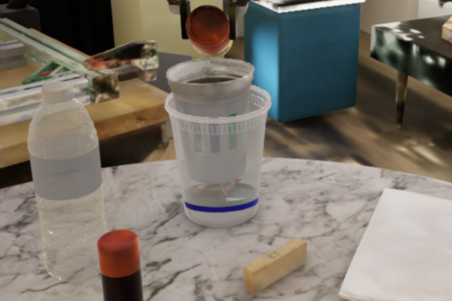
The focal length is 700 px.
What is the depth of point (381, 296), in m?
0.665
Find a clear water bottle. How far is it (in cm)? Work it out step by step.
Position in the image: (58, 194)
Endpoints: (35, 193), (103, 186)
Size in pixels = √((103 − 35)² + (193 − 186)²) = 68 px
Physical size ≈ 6.2 cm
Depth = focal length × physical size ÷ size in pixels = 700 × 6.2 ÷ 68 = 63.8 cm
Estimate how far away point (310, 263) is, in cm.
72.7
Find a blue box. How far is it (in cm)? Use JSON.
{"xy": [277, 7], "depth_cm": 271.7}
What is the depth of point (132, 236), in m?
0.444
